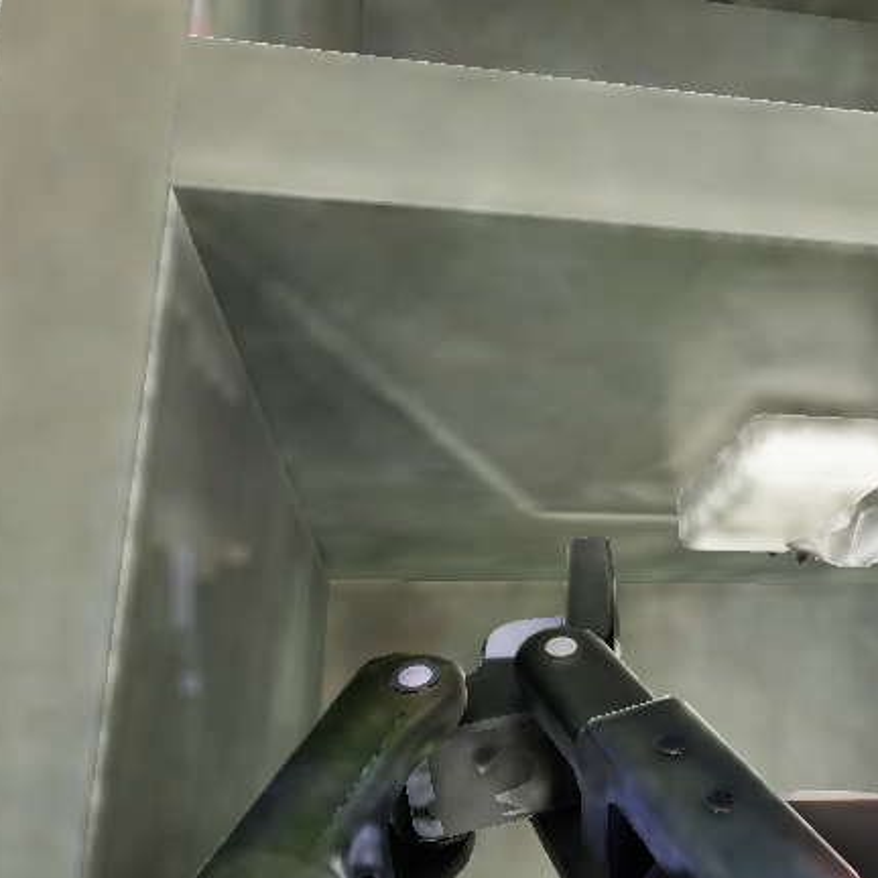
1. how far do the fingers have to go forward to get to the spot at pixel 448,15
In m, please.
0.240
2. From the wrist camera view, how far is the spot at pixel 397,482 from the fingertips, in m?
0.076
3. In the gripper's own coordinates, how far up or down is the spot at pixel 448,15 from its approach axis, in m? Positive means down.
-0.126
